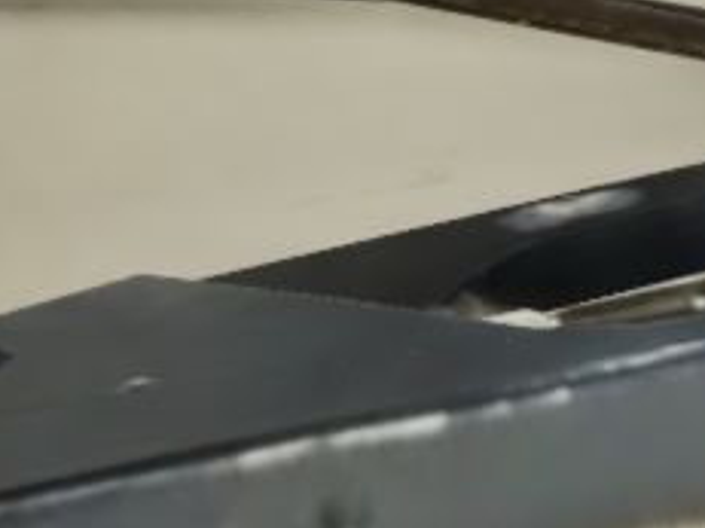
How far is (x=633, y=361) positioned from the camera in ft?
1.190

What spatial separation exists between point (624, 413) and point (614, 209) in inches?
2.19

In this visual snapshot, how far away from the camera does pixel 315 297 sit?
392 mm

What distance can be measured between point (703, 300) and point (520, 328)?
3.2cm

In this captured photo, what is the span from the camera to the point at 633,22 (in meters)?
0.440

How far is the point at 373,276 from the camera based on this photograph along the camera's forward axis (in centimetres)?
40.3

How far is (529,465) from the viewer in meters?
0.363

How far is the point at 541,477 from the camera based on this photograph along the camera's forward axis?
363 mm

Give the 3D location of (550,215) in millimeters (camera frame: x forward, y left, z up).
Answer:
(414, -26, 6)

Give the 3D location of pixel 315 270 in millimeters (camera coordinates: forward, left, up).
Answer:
(407, 5, -1)

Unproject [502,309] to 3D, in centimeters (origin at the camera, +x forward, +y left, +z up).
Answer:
(40.1, -1.9, -0.6)

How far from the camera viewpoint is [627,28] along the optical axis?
44.0 centimetres

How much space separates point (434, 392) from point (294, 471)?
0.061ft

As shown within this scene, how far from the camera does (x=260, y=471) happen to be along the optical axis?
1.170 ft

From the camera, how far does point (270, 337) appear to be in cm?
38.2
